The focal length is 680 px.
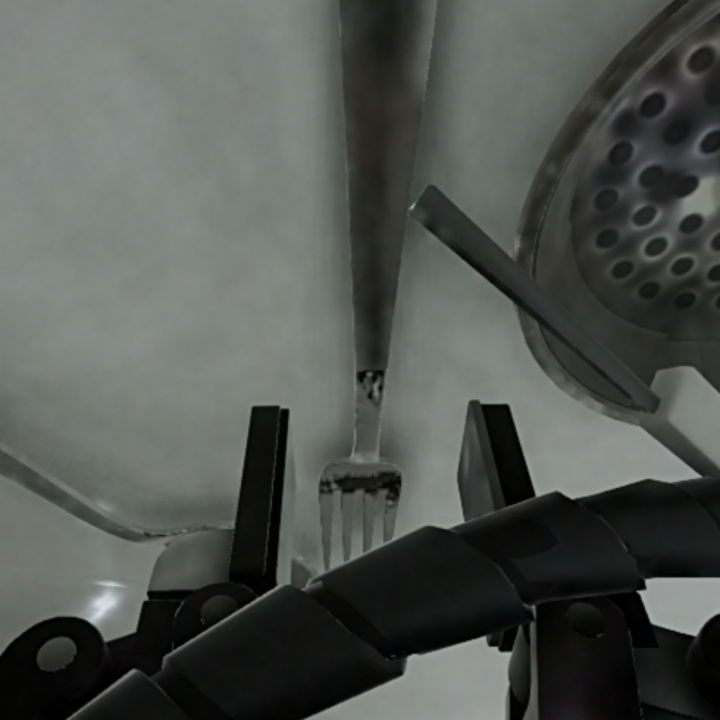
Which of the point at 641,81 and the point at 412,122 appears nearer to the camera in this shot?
the point at 641,81

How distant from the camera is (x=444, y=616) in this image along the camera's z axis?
0.190ft

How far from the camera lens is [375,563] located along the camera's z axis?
0.061 meters

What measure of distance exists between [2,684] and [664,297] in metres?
0.114

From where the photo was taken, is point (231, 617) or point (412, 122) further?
point (412, 122)

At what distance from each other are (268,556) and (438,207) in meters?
0.054

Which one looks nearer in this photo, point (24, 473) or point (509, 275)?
point (509, 275)

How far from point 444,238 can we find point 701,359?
70mm

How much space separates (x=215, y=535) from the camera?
0.103 m

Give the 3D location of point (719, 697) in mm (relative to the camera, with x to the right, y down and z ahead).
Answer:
(43, 40, 81)

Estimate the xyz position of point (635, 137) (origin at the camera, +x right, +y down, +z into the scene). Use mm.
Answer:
(39, -31, 98)

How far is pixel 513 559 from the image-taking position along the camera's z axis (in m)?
0.062

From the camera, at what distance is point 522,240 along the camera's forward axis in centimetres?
9.0

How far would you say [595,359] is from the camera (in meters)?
0.075

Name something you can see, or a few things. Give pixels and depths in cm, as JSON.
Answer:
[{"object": "fork", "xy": [378, 37], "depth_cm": 10.4}]

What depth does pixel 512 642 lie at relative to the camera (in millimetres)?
106

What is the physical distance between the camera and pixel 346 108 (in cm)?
11.0

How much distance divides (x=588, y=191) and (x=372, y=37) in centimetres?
4.0
